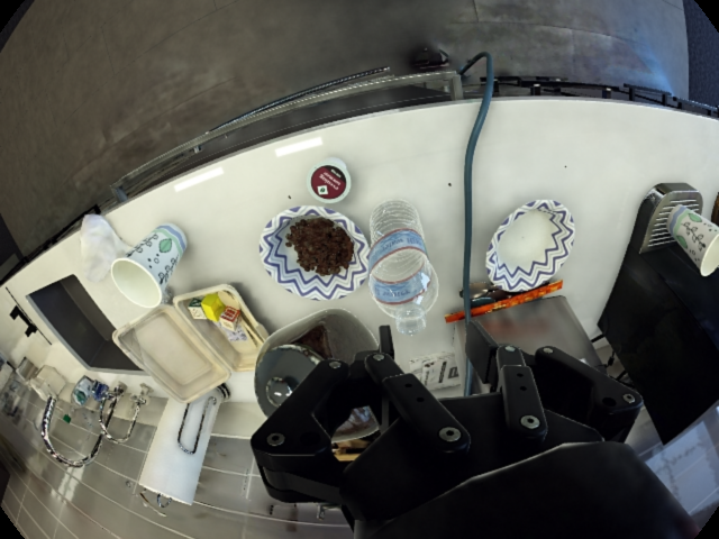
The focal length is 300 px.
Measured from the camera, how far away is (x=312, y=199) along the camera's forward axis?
0.373 metres

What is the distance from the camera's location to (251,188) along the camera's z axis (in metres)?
0.362

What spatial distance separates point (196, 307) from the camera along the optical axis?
17.79 inches

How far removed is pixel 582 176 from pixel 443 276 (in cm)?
26.9

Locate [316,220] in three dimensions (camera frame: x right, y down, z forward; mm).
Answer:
(-57, -64, 382)

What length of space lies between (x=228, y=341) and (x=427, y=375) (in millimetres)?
428

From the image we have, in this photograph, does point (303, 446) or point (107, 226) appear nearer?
point (303, 446)

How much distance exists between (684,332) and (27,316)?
1.787 meters

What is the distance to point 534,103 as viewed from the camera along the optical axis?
28.2 centimetres

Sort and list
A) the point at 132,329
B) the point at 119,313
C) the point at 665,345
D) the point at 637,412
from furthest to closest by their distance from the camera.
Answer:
the point at 119,313 → the point at 132,329 → the point at 665,345 → the point at 637,412

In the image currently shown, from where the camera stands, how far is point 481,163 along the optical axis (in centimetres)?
33.6

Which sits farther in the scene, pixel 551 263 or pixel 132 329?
pixel 132 329

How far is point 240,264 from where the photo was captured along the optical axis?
0.438 m

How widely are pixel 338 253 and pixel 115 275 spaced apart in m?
0.330

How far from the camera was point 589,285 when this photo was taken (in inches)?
17.86

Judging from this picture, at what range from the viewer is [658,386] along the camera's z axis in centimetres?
29.8

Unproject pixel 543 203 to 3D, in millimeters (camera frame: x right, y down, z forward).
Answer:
(235, -84, 323)

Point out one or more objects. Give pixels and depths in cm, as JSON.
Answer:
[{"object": "beige takeout container", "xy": [165, 350], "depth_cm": 48.6}, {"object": "clear plastic water bottle", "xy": [401, 268], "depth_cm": 24.8}, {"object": "white patterned paper cup", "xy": [142, 272], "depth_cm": 36.9}, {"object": "white paper towel roll", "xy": [173, 467], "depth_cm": 43.9}]
